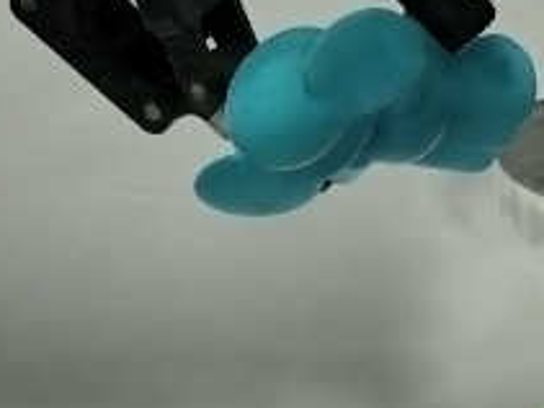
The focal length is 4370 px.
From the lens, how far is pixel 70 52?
1.24 metres

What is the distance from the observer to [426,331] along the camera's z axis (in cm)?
136.0

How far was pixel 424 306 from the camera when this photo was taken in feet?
4.53

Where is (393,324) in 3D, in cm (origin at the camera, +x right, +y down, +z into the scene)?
(3.8, 3.8, 136.8)

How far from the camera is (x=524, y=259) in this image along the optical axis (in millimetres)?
1411

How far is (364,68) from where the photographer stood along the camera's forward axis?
116.0 centimetres

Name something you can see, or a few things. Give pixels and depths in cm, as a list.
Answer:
- blue elephant toy (424,91): 118.0 cm

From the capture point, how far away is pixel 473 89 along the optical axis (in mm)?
1192

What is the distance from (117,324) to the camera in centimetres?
138.3

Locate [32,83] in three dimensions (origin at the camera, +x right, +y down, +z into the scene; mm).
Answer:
(-88, -44, 1602)

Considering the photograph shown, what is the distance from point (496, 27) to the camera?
5.339ft
